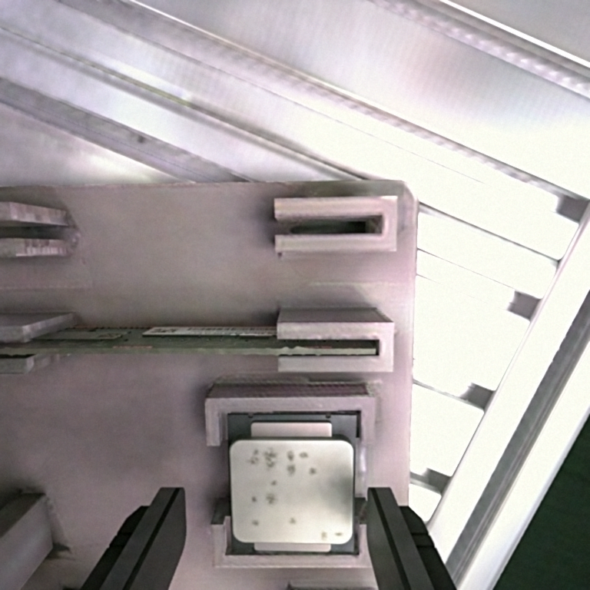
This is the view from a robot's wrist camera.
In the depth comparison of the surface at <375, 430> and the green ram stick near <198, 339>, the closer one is the green ram stick near <198, 339>.
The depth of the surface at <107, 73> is 12.4 cm.
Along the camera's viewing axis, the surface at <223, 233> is 12.2 cm out.
